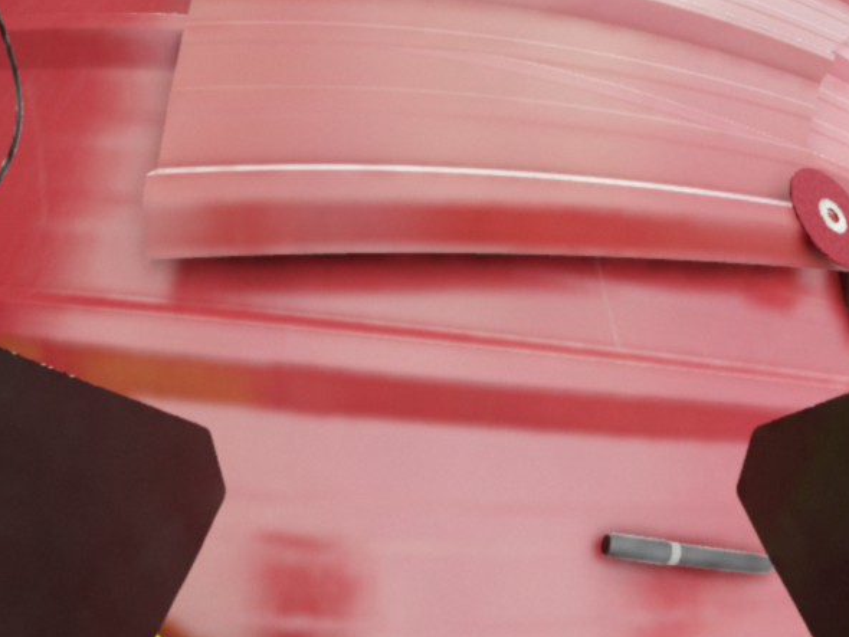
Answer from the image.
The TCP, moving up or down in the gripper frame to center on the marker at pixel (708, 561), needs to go 9.6 inches down.
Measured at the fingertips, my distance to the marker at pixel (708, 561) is 14.0 inches.
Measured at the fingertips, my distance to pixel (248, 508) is 11.3 inches.
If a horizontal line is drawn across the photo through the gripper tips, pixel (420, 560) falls below it.
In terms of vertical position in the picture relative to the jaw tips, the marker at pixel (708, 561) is further down.
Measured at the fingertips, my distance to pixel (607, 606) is 12.9 inches.
